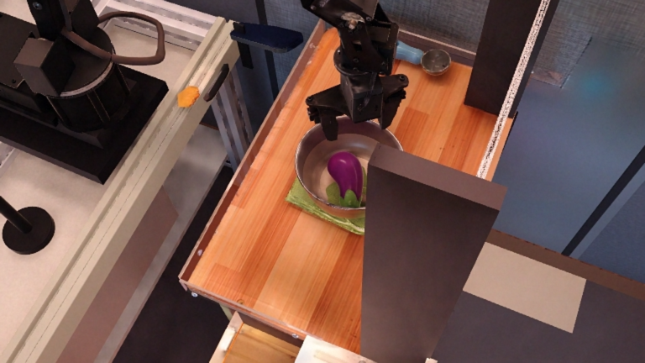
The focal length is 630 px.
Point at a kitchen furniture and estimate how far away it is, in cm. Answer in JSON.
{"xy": [235, 323], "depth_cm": 73.5}
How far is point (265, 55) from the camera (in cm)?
104.8
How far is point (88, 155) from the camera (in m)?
0.744
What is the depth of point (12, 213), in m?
0.713
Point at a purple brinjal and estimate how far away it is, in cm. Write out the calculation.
Location: (343, 173)
Opposite edges: (337, 184), (363, 174)
Span in the image = sqrt((363 - 337)^2 + (184 - 174)^2) = 28 px
Real span: about 3.1 cm
Depth = focal length * real span / span in the image = 630 * 3.1 / 28 = 69.8 cm
